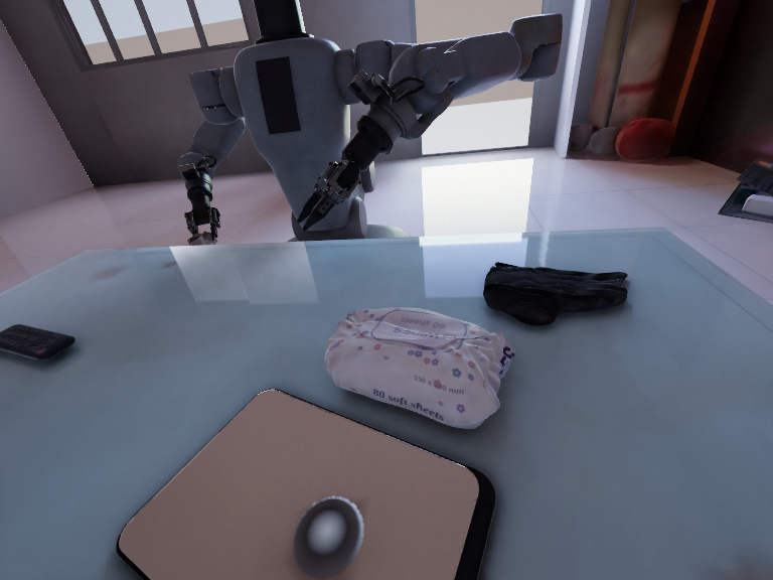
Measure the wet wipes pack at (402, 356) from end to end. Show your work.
Actual size ≈ 17.1 cm
Edges: (331, 336), (500, 385)
Apparent size = √((500 − 331)² + (385 − 336)²) = 176 px
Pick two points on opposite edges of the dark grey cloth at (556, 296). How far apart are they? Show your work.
Actual size ≈ 17.8 cm
Edges: (483, 291), (624, 302)
Apparent size = √((624 − 483)² + (302 − 291)²) = 141 px
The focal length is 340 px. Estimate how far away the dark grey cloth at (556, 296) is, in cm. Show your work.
Depth = focal length × actual size / apparent size = 340 × 17.8 / 141 = 42.9 cm
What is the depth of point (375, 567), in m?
0.23
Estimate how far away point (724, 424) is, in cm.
29.3
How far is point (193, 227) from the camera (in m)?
0.98
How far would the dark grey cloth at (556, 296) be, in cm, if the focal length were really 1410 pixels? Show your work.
Depth = focal length × actual size / apparent size = 1410 × 17.8 / 141 = 178.0 cm
